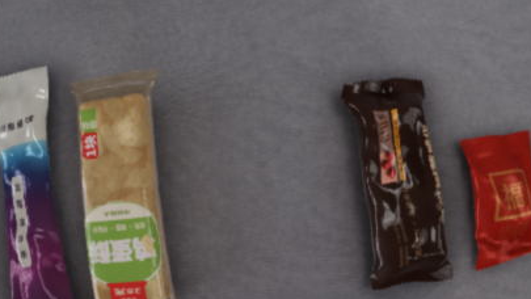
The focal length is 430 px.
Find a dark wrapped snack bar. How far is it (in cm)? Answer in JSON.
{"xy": [390, 110], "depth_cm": 22.4}
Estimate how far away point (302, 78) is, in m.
0.252
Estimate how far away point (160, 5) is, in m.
0.264
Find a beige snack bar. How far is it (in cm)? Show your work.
Position in the image: (113, 131)
Endpoints: (84, 214), (161, 204)
Apparent size = sqrt((161 - 84)^2 + (214 - 204)^2) = 78 px
Physical size ≈ 4.0 cm
Depth = focal length * physical size / apparent size = 430 * 4.0 / 78 = 22.1 cm
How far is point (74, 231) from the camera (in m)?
0.234
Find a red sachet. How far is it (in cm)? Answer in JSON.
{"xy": [517, 192], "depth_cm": 21.8}
